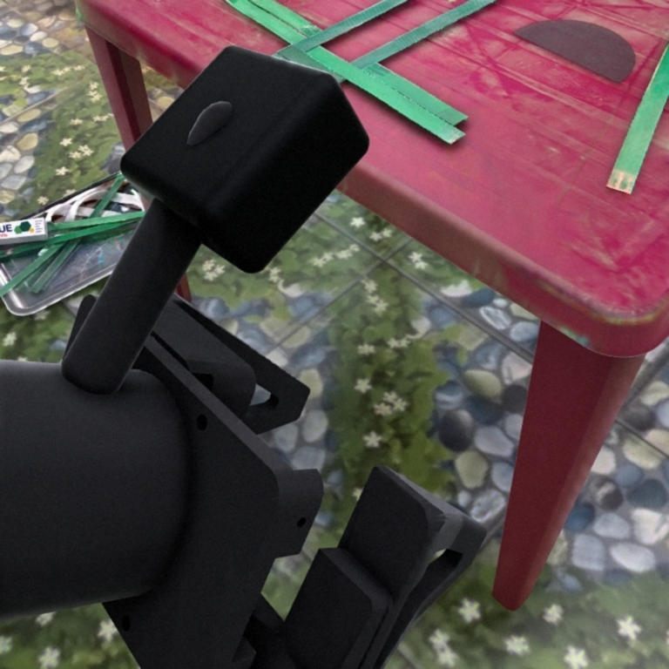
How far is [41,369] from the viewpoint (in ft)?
0.51

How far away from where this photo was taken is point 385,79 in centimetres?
52.3

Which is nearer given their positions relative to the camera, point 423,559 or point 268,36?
point 423,559

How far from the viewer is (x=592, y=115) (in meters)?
0.49

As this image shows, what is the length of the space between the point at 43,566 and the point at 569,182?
402mm

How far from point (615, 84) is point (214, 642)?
1.623ft

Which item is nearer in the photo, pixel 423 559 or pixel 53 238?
pixel 423 559

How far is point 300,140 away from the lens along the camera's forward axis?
0.14 m

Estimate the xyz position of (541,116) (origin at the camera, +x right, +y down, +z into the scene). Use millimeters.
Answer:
(146, -154, 492)

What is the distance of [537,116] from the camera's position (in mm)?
492

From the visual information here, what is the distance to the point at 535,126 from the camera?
1.593 ft

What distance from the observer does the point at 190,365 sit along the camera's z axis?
176mm

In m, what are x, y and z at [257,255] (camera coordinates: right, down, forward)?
(-0.016, -0.017, 0.147)

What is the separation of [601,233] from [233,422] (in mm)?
332

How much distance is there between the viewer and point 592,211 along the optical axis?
432 millimetres

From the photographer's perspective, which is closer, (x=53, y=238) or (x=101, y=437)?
(x=101, y=437)

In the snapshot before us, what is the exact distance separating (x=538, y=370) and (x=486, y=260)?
0.09m

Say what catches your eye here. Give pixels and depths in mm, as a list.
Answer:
- dark semicircle (563, 37): 546 mm
- white glue box (35, 233): 1120 mm
- white curved strips (58, 211): 1175 mm
- long green strip (622, 166): 452 mm
- dark green strip (84, 233): 1134 mm
